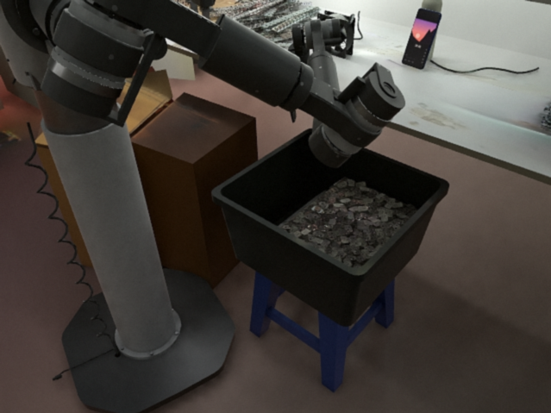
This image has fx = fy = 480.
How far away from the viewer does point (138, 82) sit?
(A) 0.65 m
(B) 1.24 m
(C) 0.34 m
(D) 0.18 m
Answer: A
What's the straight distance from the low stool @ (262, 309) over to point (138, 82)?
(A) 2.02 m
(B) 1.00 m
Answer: B
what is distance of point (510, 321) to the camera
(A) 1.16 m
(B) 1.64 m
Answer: B
